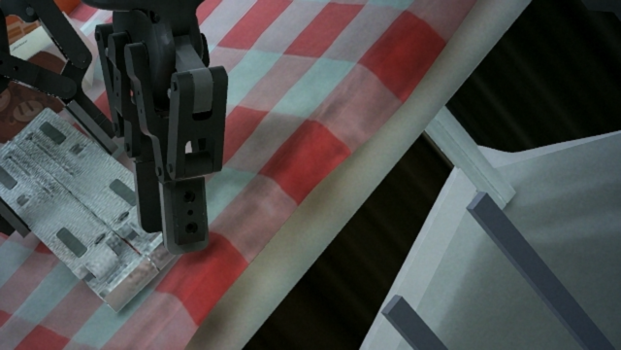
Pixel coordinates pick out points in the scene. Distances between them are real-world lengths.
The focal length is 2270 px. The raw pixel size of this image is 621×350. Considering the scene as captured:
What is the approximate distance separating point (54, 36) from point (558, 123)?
0.981m

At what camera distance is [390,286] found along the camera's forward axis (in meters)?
2.194

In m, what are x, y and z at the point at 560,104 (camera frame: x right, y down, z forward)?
(0.236, -0.067, 2.146)

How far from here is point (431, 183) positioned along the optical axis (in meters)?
2.259

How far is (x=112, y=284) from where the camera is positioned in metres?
1.137

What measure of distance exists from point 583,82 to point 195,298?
1.042 m

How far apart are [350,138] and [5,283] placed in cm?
23.2

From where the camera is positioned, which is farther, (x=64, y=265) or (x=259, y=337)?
(x=259, y=337)

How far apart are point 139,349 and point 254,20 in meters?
0.272

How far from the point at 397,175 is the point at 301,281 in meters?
0.179

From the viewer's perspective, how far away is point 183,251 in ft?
3.691

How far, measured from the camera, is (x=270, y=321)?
2074 mm

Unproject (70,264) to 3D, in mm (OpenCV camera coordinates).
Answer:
(-126, 47, 1195)

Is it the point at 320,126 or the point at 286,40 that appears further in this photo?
the point at 286,40

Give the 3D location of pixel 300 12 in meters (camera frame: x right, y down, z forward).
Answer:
(-0.006, -0.092, 1.280)

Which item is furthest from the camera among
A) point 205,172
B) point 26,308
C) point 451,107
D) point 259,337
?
point 451,107

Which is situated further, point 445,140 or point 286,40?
point 445,140

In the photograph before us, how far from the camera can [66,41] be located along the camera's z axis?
4.155 feet

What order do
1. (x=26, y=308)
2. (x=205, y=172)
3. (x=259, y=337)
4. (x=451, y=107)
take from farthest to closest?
(x=451, y=107), (x=259, y=337), (x=26, y=308), (x=205, y=172)

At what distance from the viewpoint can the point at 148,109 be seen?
1098 millimetres

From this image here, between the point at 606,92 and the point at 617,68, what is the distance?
0.115ft

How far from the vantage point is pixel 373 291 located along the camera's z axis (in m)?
2.175

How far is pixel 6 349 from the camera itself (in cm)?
120.1
